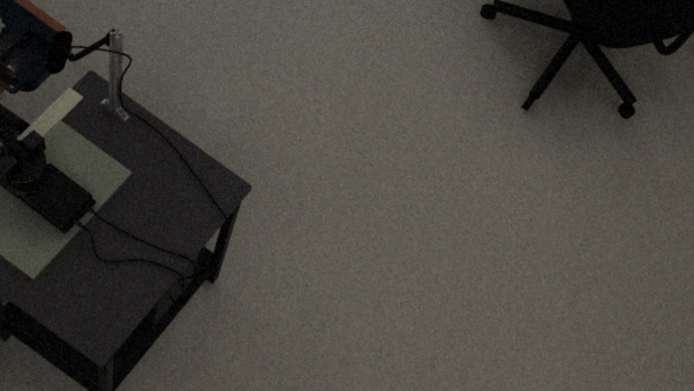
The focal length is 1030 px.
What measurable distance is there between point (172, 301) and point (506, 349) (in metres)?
1.037

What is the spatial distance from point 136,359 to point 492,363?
41.71 inches

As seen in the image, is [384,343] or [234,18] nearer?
[384,343]

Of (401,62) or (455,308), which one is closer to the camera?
(455,308)

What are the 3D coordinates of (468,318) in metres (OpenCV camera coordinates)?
(0.371, 0.375, 3.128)

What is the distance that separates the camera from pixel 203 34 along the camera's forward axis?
130.59 inches

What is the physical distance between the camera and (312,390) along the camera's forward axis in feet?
9.656

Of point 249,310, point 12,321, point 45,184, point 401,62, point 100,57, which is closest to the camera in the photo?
point 45,184

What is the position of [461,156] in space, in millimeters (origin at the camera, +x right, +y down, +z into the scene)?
(374, -128, 3343)

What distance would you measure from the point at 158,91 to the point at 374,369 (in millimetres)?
1075

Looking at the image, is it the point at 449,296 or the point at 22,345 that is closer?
the point at 22,345

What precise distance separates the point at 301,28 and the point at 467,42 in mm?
576

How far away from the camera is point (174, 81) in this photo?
3.230 m

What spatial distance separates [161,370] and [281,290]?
0.411 meters

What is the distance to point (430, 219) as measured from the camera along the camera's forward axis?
3.230 metres

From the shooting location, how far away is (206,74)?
128.48 inches

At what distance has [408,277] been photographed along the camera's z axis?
3.138m

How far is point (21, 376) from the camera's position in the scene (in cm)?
279.9

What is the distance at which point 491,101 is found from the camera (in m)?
3.451

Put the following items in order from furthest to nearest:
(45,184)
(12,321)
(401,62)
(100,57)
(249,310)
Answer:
1. (401,62)
2. (100,57)
3. (249,310)
4. (12,321)
5. (45,184)

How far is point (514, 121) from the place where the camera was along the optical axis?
344.0 centimetres

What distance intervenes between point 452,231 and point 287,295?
1.868 feet

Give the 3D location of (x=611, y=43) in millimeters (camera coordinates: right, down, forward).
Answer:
(804, -462, 3087)
